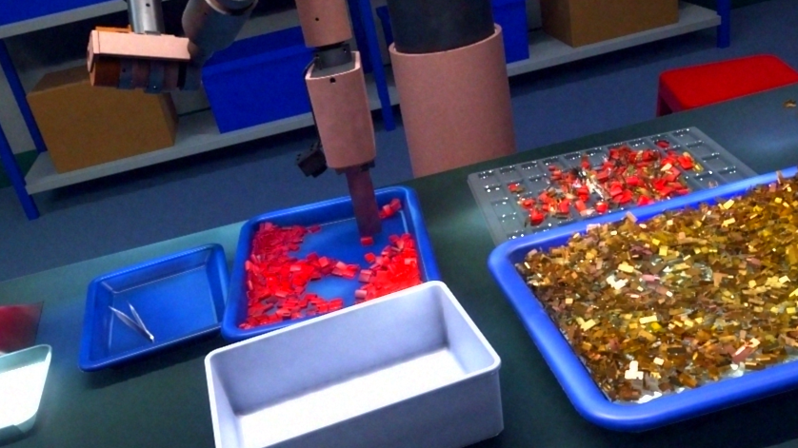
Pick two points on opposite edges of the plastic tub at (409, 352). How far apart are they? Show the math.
Physical size ≈ 19.1 cm
Edges: (215, 442), (490, 345)
Size in pixels = √((490 − 215)² + (442 − 345)²) = 292 px
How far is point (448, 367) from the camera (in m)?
0.623
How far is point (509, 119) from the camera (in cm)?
128.0
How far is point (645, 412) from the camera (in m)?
0.488
